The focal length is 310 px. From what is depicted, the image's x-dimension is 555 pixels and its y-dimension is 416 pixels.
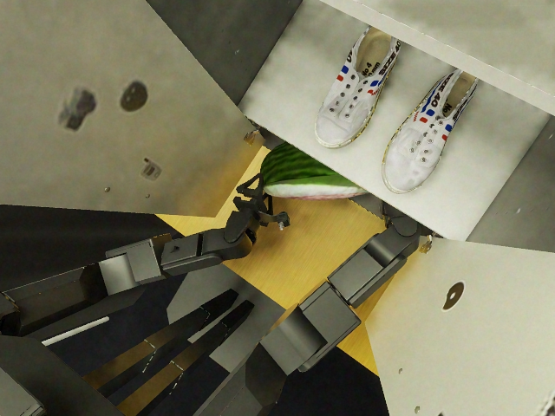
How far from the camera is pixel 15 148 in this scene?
0.304m

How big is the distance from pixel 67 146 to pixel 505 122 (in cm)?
70.1

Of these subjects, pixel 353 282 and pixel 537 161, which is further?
pixel 353 282

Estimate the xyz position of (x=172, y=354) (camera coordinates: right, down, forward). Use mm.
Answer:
(-616, 855, 1819)

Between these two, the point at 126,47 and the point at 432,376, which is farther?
the point at 432,376

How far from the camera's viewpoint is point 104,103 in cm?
36.0

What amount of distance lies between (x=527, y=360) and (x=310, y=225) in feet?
2.387

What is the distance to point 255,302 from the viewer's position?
1.495 metres

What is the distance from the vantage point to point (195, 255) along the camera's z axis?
711 mm

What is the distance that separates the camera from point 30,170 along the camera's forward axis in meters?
0.331

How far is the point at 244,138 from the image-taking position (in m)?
0.738

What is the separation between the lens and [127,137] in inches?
16.59

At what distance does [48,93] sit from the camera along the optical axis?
0.300m

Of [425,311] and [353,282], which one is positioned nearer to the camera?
[425,311]

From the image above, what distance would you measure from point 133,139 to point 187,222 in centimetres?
64.4

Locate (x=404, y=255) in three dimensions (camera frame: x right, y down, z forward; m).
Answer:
(0.259, 0.096, 0.633)

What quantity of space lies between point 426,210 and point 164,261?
0.585 metres

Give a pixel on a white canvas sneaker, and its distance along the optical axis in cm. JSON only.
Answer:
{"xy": [410, 160], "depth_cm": 55.9}
